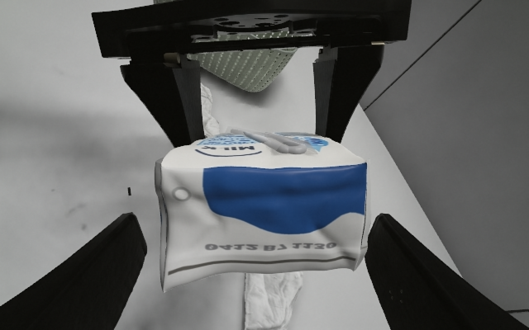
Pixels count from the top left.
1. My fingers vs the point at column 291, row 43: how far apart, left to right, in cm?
1.7 right
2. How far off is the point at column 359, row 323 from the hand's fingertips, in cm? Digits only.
26.6
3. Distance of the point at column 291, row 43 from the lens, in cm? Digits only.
12.7
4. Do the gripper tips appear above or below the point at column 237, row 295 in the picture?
above
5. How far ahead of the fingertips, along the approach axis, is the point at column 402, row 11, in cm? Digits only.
6.6
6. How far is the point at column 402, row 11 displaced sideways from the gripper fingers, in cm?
6.6 right
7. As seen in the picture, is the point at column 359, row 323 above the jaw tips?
no
